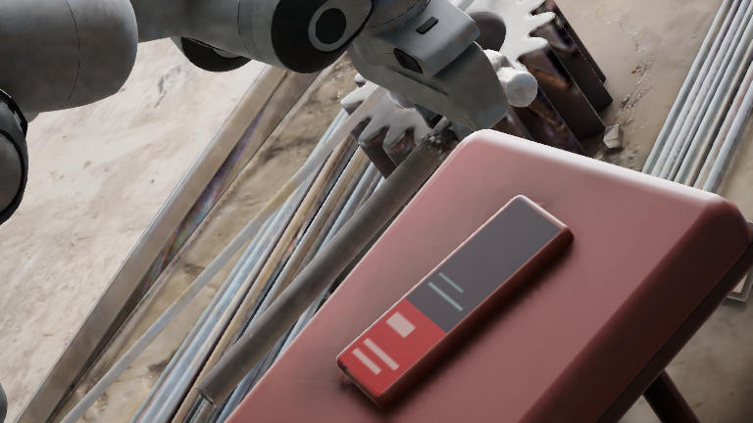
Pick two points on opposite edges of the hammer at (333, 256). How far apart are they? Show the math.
Real size ~ 33.3 cm
Edge pixels: (204, 398), (449, 131)
Apparent size = sqrt((449 - 204)**2 + (398 - 131)**2) = 362 px
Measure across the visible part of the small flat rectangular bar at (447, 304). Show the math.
Real size ~ 17.6 cm
Edge pixels: (357, 386), (549, 213)
Apparent size = sqrt((549 - 357)**2 + (386 - 213)**2) = 258 px
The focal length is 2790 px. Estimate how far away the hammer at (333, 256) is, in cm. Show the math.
Distance from the camera = focal length * real size / apparent size = 2790 * 33.3 / 362 = 256.6 cm
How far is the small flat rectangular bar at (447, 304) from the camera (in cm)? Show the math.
Distance from the camera = focal length * real size / apparent size = 2790 * 17.6 / 258 = 190.3 cm
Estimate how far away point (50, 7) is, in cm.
220.7
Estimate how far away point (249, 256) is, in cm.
299.5
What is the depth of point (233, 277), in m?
2.999
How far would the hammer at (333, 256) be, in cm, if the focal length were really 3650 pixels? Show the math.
Distance from the camera = focal length * real size / apparent size = 3650 * 33.3 / 362 = 335.8 cm
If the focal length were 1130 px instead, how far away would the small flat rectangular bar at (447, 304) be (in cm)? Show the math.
Distance from the camera = focal length * real size / apparent size = 1130 * 17.6 / 258 = 77.1 cm
